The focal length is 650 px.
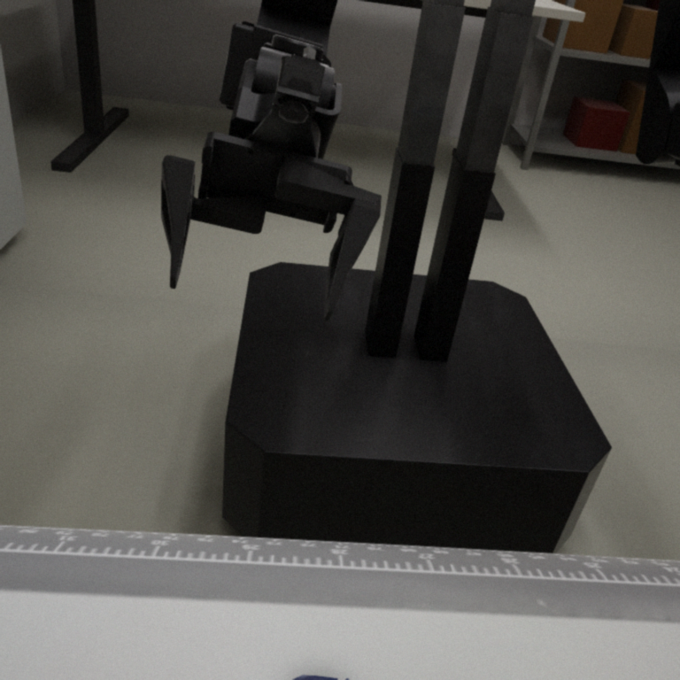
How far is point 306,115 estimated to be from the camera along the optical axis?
385mm

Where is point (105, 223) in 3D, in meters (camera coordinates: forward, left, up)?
(2.024, 0.731, 0.364)

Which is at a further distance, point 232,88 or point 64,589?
point 232,88

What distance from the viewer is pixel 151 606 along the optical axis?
6.24 inches

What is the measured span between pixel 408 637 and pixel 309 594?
0.027 metres

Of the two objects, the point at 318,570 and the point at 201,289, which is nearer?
the point at 318,570

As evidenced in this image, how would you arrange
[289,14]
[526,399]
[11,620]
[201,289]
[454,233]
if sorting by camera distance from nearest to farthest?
[11,620] → [289,14] → [454,233] → [526,399] → [201,289]

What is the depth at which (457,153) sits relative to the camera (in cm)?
102.9

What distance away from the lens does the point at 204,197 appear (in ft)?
1.553

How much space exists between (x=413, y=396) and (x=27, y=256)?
1.260 meters

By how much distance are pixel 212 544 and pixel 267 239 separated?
193.5 cm

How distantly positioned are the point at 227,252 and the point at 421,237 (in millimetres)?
689

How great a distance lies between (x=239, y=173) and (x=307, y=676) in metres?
0.374

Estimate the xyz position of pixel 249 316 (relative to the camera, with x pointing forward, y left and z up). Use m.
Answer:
(1.217, 0.170, 0.044)

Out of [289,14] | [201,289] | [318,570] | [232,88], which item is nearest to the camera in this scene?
[318,570]

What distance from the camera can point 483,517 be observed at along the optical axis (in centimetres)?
101.1

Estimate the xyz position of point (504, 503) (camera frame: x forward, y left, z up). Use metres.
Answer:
(0.995, -0.252, -0.251)

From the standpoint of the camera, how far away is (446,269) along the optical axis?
106.6 cm

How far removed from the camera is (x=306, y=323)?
1221 mm

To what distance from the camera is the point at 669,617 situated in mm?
174

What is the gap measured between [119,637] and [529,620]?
0.102 metres

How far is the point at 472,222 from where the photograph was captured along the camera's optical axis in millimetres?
1023

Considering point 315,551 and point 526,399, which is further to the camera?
point 526,399
